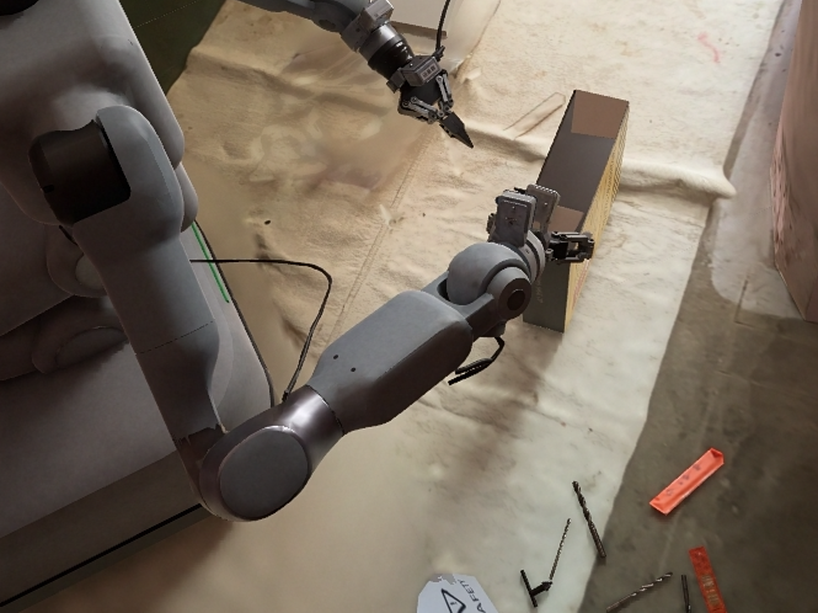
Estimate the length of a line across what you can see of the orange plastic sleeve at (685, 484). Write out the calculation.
Actual size ≈ 12.9 cm
Opposite edges: (657, 509), (721, 453)
Size in the image = √((721 − 657)² + (509 − 453)²) = 85 px
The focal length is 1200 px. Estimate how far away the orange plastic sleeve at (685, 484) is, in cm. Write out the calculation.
Distance = focal length × actual size ÷ size in the image = 1200 × 12.9 ÷ 85 = 182.1 cm
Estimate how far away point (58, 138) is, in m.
1.180
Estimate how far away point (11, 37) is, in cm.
123.3
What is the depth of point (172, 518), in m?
1.699
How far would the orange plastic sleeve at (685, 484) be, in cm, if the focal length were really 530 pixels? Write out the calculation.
Distance = focal length × actual size ÷ size in the image = 530 × 12.9 ÷ 85 = 80.4 cm
